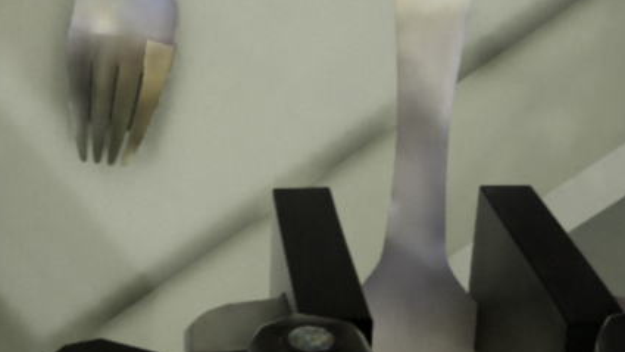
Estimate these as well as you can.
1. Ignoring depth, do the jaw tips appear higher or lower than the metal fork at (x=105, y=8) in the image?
Lower.
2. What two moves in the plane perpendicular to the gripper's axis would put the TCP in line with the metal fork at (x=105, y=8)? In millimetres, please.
Left 47 millimetres / down 35 millimetres.
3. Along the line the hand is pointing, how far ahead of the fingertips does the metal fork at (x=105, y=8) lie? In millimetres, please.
241 millimetres.
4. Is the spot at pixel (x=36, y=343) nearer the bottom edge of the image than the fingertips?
Yes.
